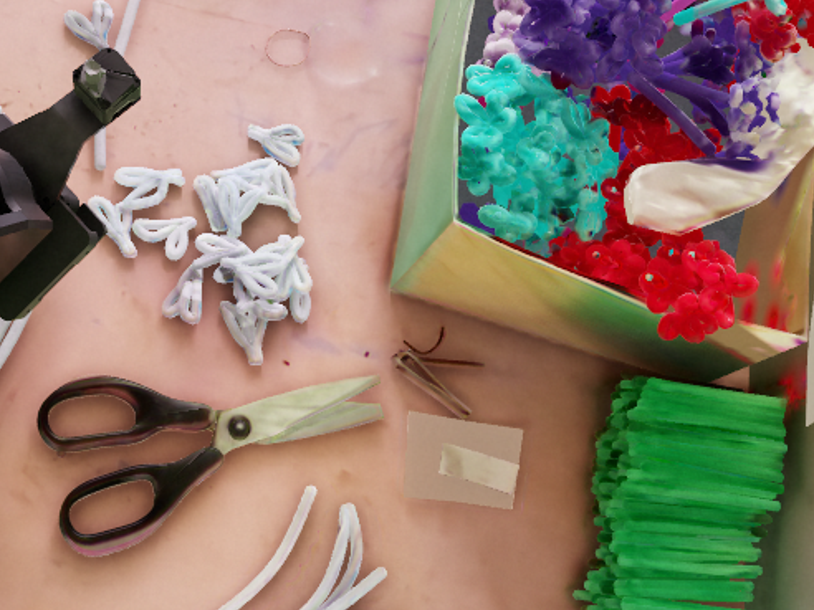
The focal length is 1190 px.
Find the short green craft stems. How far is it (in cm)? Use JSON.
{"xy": [697, 486], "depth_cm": 72.5}
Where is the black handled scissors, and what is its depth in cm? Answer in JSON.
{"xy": [300, 420], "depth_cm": 73.4}
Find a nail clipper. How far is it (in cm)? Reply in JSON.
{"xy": [437, 387], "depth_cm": 75.5}
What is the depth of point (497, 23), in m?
0.703
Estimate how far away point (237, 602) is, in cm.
70.5
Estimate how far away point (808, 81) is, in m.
0.682
